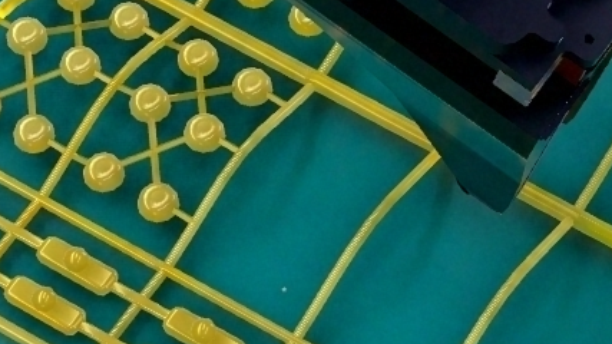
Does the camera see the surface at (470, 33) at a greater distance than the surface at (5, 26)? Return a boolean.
false
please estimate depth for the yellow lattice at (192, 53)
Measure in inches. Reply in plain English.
The yellow lattice at (192, 53) sits 38.8 in from the camera.
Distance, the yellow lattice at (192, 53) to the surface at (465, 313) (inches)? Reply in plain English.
Taking depth into account, the yellow lattice at (192, 53) and the surface at (465, 313) are 3.8 in apart.
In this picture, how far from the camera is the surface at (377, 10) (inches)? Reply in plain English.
In this image, the depth of the surface at (377, 10) is roughly 34.5 in.
